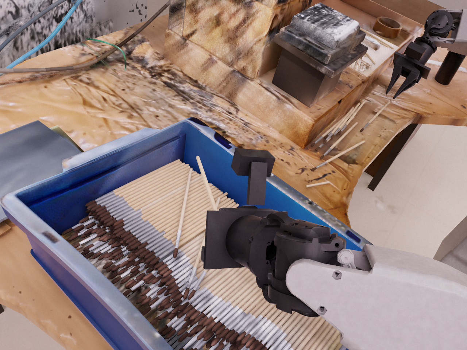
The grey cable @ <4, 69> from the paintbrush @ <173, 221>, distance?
About 0.519m, straight-line.

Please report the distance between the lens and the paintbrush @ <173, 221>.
About 0.642m from the camera.

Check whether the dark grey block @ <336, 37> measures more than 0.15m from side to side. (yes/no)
yes

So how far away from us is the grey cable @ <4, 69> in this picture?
Close to 0.832m.

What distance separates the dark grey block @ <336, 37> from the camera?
It's 0.800m away.

